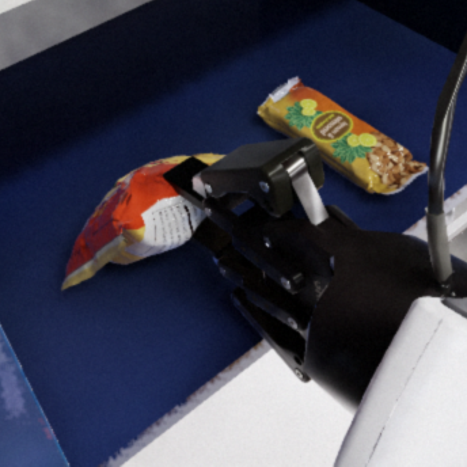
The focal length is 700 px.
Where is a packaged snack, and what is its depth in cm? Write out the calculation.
Pixel: (374, 158)
Endpoints: (326, 164), (356, 118)
Apparent size = √((356 − 326)² + (164 − 118)²) = 55 px
True size ≈ 3.9 cm
Distance = focal length × true size / apparent size = 700 × 3.9 / 55 = 49.6 cm
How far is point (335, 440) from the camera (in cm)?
100.2
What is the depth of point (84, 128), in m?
0.526
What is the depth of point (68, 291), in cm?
42.3
